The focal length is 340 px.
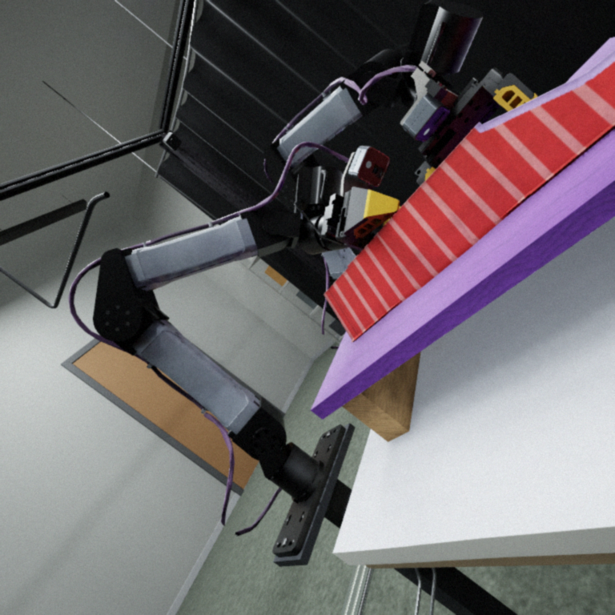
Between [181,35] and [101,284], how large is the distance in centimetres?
169.0

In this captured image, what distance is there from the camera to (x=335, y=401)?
0.415m

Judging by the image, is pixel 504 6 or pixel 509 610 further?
pixel 504 6

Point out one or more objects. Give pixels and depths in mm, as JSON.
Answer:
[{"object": "shirt", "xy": [528, 130], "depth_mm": 297}, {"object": "board", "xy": [371, 391], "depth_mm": 432}]

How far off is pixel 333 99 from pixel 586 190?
1.360 ft

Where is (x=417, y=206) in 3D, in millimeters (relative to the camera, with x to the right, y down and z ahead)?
(118, -109, 371)

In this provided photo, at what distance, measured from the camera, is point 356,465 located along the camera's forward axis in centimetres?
185.2

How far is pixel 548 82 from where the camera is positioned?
129.9 centimetres

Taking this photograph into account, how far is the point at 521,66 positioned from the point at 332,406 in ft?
5.122

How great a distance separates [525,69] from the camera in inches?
51.21

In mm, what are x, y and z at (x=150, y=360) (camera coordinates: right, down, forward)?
(-222, 76, 489)

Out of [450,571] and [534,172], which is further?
[450,571]

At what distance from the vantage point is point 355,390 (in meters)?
0.393

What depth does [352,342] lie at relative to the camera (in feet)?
1.606

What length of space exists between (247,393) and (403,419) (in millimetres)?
229

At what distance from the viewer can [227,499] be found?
19.16 inches

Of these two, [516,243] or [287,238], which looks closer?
[516,243]

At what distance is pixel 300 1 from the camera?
1.486 meters
